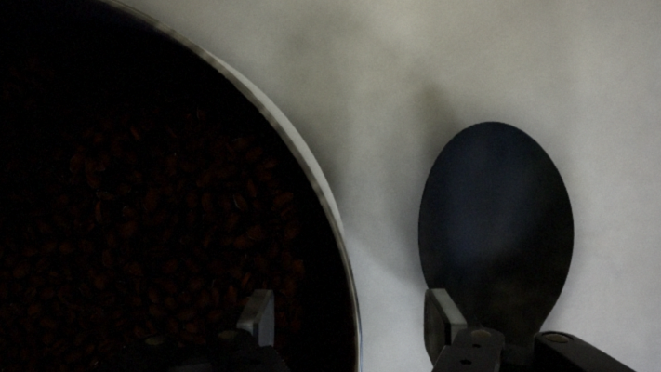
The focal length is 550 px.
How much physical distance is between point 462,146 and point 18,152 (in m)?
0.217

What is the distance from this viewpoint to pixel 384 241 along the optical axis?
282 millimetres

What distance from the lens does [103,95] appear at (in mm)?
262

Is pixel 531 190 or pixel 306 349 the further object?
pixel 306 349

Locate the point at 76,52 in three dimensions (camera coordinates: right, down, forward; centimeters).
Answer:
(-11.9, -6.3, 25.9)

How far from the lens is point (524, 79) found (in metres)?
0.272

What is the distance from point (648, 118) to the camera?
0.274 metres

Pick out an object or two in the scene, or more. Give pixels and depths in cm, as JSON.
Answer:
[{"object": "coffee beans", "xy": [214, 131], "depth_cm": 26.3}]

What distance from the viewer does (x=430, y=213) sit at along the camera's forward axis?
0.830 feet

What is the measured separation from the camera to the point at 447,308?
0.553 ft

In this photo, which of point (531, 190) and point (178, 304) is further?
point (178, 304)

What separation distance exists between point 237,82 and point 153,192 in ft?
0.397

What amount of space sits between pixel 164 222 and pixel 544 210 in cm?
18.5

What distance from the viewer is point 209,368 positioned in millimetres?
141

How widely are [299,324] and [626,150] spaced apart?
18.6cm

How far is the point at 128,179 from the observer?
0.873 feet

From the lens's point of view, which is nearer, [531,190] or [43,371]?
[531,190]

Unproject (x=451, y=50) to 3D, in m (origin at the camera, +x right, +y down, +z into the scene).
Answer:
(0.060, -0.067, 0.270)
